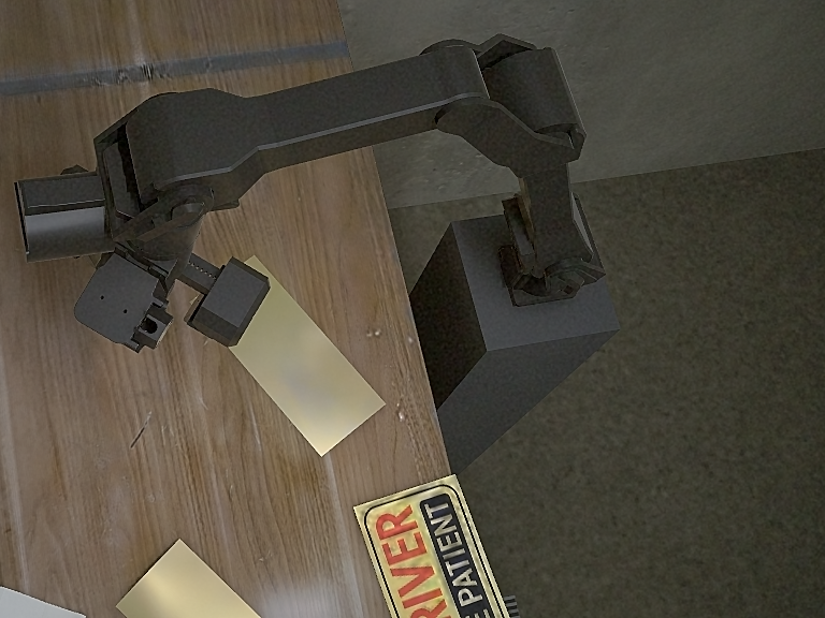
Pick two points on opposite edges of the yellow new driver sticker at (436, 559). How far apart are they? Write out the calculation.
Physical span: about 10.0 cm
Endpoints: (379, 580), (481, 544)
Span in the image = sqrt((481 - 379)^2 + (580 - 544)^2) = 108 px
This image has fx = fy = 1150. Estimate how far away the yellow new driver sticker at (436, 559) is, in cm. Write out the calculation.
Depth = focal length * physical span / span in the image = 1150 * 10.0 / 108 = 106.5 cm
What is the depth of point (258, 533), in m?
1.02
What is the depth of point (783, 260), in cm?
218.1
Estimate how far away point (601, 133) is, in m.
2.02
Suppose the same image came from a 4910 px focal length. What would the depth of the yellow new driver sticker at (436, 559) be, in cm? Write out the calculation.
Depth = focal length * physical span / span in the image = 4910 * 10.0 / 108 = 454.6 cm
